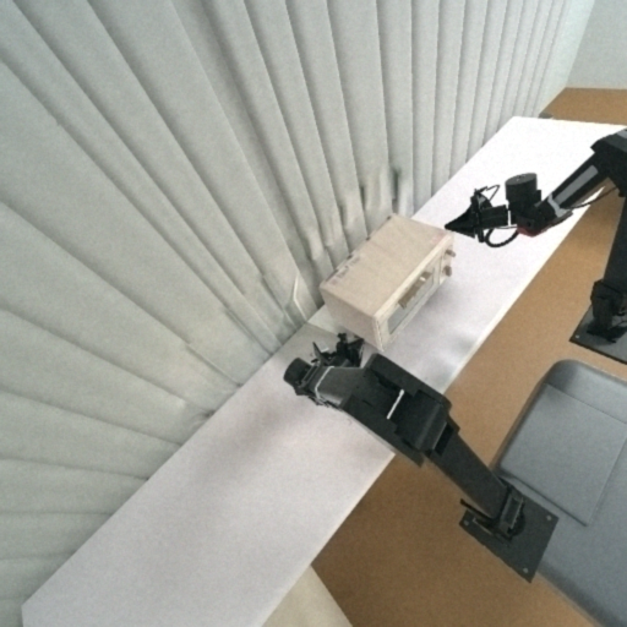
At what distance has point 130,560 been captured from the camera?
0.77 m

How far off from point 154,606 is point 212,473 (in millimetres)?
294

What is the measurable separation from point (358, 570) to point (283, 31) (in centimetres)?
172.1

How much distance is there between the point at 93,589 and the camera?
0.76m

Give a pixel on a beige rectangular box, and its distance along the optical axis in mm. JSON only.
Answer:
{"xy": [383, 288], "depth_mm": 774}

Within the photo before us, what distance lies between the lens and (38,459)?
2.058ft

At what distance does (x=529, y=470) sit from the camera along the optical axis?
2.220 ft

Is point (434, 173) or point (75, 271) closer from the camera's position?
point (75, 271)

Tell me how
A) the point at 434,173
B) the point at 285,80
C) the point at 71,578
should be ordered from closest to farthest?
the point at 285,80
the point at 71,578
the point at 434,173

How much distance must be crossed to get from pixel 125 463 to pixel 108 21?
36.59 inches

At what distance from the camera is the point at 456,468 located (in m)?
0.37

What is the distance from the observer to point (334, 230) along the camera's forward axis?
916mm

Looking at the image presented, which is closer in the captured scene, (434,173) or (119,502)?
(119,502)

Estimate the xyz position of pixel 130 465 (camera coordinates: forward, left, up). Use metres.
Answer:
(0.811, 0.509, -0.424)

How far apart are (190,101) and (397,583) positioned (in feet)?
5.40

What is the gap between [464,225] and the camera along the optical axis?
812mm

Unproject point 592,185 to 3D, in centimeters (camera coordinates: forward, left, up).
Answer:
(53.3, -50.9, 23.4)

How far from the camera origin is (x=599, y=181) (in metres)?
0.52
